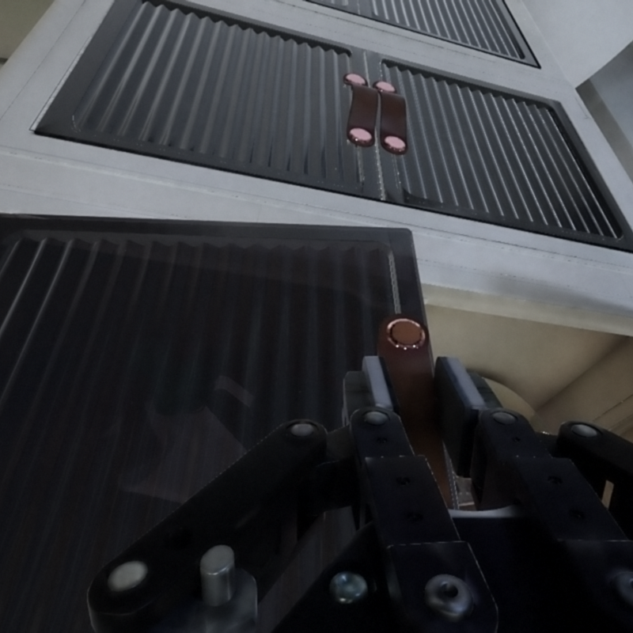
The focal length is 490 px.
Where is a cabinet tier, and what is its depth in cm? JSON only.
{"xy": [461, 169], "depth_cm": 36.7}
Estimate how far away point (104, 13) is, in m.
0.348
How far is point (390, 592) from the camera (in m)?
0.072
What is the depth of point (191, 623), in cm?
7.5
